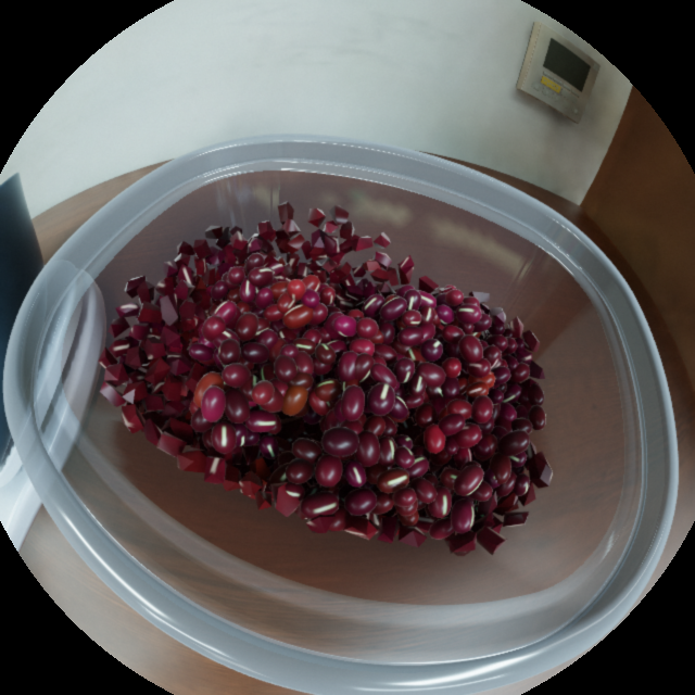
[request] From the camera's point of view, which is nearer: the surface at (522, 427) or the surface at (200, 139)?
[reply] The surface at (522, 427).
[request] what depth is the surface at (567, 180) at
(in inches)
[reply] It's roughly 11.3 inches from the lens.
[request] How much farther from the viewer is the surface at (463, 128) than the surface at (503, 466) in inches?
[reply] by 7.7 inches
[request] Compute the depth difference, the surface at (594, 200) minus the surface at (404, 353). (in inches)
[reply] The surface at (594, 200) is farther by 7.9 inches.
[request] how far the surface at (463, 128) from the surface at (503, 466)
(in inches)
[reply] My estimate is 15.7 inches.
